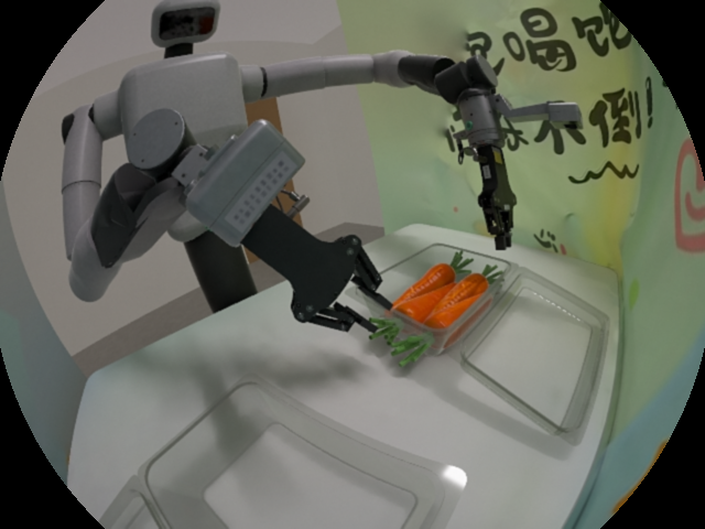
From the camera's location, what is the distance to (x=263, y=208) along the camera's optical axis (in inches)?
3.21

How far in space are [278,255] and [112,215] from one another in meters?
0.19

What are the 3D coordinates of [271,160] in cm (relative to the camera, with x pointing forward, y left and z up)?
(7.8, 2.8, 3.6)

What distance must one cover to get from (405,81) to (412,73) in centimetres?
5.9

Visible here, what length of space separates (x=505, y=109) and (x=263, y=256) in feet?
1.15

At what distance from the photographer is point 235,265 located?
0.50 meters

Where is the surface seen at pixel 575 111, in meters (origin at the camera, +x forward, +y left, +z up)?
(0.165, -0.257, 0.176)

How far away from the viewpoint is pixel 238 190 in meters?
0.07

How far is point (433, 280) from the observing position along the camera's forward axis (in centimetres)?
37.9

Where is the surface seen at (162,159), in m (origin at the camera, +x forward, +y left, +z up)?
(0.146, 0.151, 0.084)

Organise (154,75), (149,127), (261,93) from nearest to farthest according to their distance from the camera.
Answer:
(149,127) < (154,75) < (261,93)

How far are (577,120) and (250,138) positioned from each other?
331 millimetres

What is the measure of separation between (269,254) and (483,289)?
0.30 metres

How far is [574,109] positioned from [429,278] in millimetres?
325

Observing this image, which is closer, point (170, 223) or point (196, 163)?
point (196, 163)

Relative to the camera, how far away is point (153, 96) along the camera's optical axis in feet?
0.87

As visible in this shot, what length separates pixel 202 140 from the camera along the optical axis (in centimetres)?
36.1

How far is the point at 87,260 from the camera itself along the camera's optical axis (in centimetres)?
19.4

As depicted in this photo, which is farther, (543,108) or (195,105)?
(195,105)

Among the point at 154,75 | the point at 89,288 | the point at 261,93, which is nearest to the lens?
the point at 89,288

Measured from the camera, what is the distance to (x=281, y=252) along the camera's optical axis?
0.20 m

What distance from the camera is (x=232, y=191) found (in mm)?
73

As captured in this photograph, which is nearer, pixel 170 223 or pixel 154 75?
pixel 170 223
